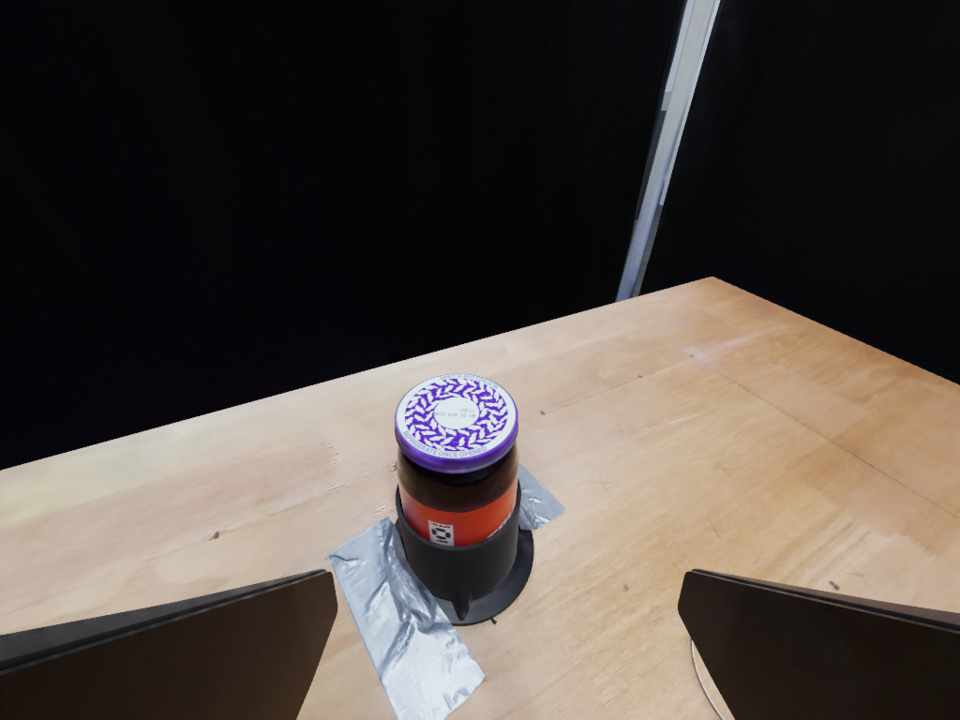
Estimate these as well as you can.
Prompt: Estimate the distance from the camera to point (522, 510). Reply in plain English.
Response: I'd estimate 29.9 cm.

Prompt: Would a 10 cm advance of the TCP along its approach vector fall short of point (654, 421)? Yes or no?
Response: yes

Prompt: How far forward along the approach axis does point (544, 515) sit relative to the gripper's fingertips? Reply in plain English.
Response: That'd be 18.3 cm.

Prompt: Figure out whether point (544, 515) lies left or right of the hand. Reply in plain English.
Response: Right, that's it.

Prompt: How far sideways must you move the gripper to be aligned with point (522, 510)? Reply in plain English.
Response: That's 2.7 cm to the right.

Prompt: You're trying to reach point (654, 421). Move left or right? Reply in plain English.
Response: I'd say right.

